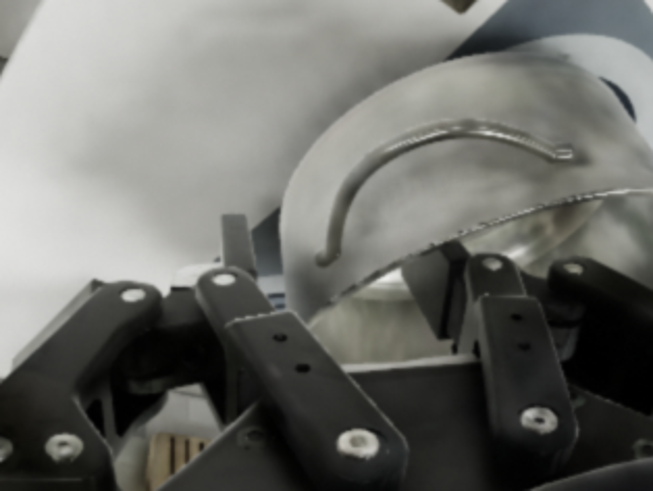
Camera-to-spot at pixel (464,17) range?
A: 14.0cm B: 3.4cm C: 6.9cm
A
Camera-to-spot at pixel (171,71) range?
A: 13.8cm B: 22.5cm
A
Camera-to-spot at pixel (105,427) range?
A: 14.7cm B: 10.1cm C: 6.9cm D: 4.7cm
B
